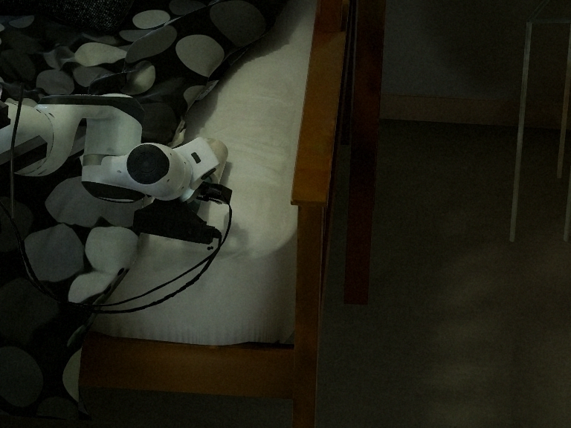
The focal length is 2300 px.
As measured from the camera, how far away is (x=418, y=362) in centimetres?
508.8

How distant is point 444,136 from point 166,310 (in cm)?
176.0

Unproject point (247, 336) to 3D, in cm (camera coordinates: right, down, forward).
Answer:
(-7.1, 22.5, 424.9)

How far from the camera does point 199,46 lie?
4507 mm

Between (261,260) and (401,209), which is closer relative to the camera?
(261,260)

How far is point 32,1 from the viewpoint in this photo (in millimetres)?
4694

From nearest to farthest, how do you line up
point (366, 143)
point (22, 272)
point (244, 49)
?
point (22, 272), point (244, 49), point (366, 143)

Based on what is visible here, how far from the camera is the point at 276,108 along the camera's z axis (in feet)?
14.811

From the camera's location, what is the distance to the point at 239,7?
15.063 ft

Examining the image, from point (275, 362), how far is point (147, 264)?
30.3 cm

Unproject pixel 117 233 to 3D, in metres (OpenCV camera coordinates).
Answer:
(-0.303, 0.035, 4.149)

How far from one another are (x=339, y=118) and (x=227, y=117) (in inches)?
25.95

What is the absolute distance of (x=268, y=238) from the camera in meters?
4.199

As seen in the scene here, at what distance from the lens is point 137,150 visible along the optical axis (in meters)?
3.892

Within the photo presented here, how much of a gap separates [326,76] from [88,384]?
0.729m

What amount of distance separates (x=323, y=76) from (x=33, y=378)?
790mm

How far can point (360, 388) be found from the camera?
501.2cm

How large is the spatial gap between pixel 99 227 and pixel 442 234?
59.70 inches

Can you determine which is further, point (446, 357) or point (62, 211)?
point (446, 357)

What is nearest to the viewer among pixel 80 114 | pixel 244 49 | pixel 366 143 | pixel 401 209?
pixel 80 114

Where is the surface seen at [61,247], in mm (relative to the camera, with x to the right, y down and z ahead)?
(-401, 59, 4124)

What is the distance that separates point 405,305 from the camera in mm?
5256

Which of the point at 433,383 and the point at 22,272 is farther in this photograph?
the point at 433,383
